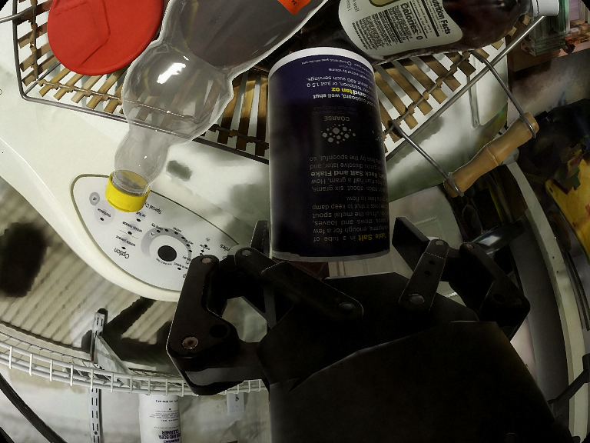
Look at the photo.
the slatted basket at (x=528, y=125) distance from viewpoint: 0.124 meters.
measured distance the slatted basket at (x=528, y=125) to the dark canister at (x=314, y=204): 0.185 meters.
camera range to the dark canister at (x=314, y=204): 0.138 meters.
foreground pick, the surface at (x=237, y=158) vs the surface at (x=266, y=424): The surface at (x=237, y=158).
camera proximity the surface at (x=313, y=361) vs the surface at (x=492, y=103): The surface at (x=313, y=361).
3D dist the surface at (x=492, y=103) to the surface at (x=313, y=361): 0.427 meters.
